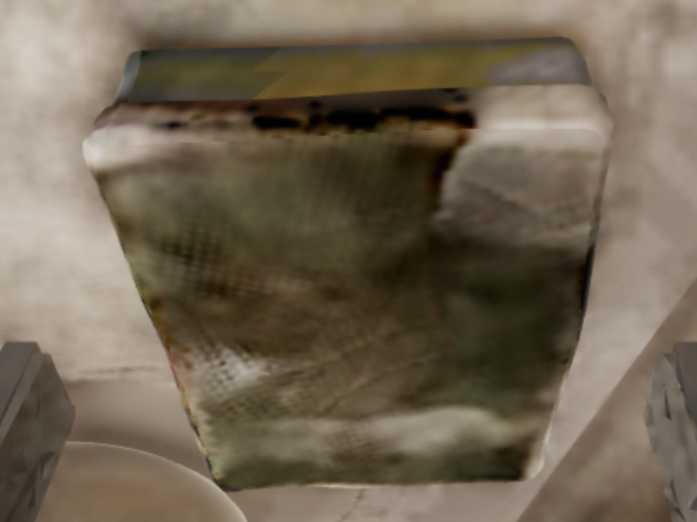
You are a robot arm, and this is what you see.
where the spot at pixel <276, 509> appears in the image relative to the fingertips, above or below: Below
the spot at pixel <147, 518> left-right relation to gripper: Left
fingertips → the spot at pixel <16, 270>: 2.7 inches
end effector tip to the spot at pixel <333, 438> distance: 1.3 inches
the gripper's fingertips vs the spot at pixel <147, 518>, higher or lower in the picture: Higher
